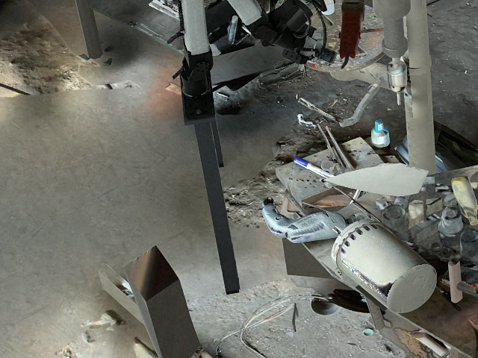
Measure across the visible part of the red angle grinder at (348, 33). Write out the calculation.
True span: about 5.8 cm
Endpoints: (339, 33), (361, 35)
Apparent span = sqrt((361 - 339)^2 + (35 - 33)^2) = 22 px
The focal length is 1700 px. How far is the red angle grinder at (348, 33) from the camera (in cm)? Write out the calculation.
Distance from the camera = focal length * true span / apparent span = 1700 * 5.8 / 22 = 448.2 cm
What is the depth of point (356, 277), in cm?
422.5
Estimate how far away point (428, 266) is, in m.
4.152
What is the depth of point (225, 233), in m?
4.719
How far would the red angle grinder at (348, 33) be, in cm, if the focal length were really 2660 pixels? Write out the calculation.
Distance from the camera = focal length * true span / apparent span = 2660 * 5.8 / 22 = 701.3 cm
